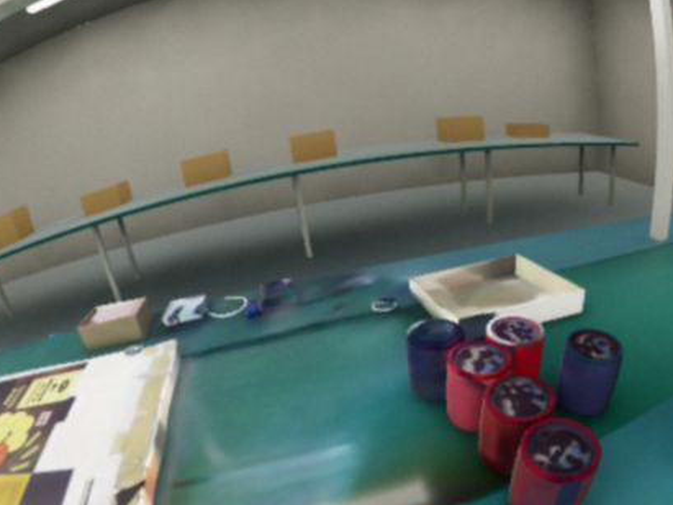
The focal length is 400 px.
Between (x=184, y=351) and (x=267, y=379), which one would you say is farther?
(x=184, y=351)

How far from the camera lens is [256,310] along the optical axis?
785mm

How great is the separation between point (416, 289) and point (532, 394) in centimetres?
39.5

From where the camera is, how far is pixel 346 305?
775mm

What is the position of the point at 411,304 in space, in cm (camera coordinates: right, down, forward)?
(14.2, 9.6, 74.3)

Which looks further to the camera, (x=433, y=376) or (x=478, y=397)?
(x=433, y=376)

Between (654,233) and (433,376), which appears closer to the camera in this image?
(433,376)

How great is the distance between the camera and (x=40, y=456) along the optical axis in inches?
16.42

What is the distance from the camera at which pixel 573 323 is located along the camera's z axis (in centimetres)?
59.4

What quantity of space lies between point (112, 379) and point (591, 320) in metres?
0.838

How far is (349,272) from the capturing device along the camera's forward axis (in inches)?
36.56

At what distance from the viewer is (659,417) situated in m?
0.358

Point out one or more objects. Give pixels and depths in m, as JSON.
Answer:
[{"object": "blue speaker", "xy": [583, 379], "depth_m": 0.383}, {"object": "small carton", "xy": [131, 322], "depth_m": 0.757}, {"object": "red speaker", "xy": [516, 410], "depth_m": 0.335}]

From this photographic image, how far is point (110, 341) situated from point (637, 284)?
1.134 meters

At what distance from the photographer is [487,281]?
2.558 feet

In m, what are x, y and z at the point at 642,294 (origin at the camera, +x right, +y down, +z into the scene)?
(0.613, 0.063, 0.641)

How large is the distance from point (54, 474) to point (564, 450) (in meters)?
0.598

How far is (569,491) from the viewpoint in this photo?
0.242 m
